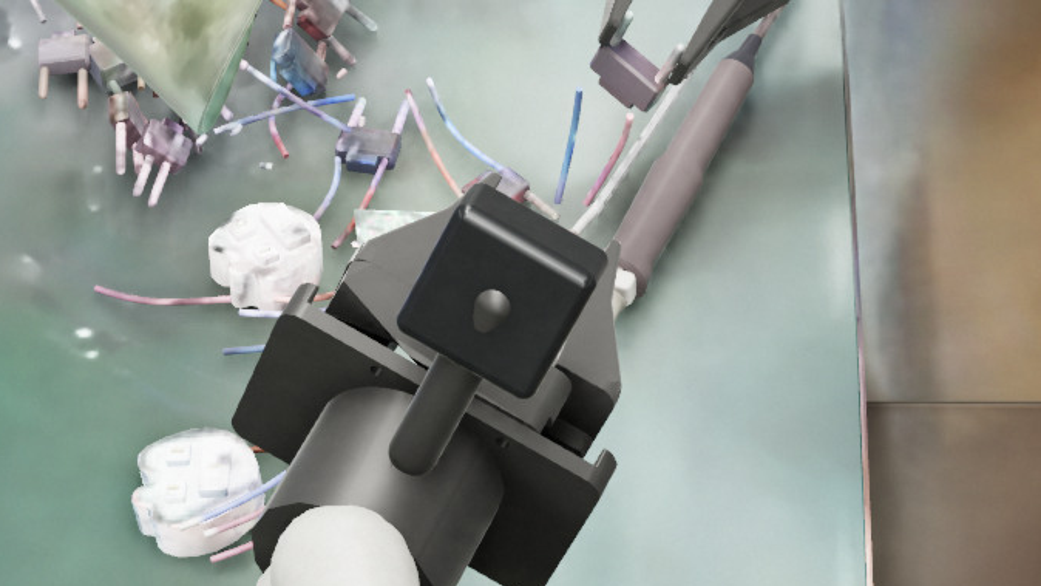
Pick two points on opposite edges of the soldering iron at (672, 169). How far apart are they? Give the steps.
Real size ≈ 1.9 cm
Edge pixels: (655, 160), (701, 185)
Size in the image = √((701 - 655)² + (185 - 160)²) = 52 px
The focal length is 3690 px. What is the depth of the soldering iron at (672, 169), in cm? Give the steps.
Depth = focal length · real size / size in the image = 3690 · 1.9 / 52 = 134.8 cm
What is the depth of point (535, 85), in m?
1.36
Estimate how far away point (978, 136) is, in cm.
174.4
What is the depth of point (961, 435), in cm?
165.3
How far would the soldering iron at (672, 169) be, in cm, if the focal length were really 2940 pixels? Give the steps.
Depth = focal length · real size / size in the image = 2940 · 1.9 / 52 = 107.4 cm
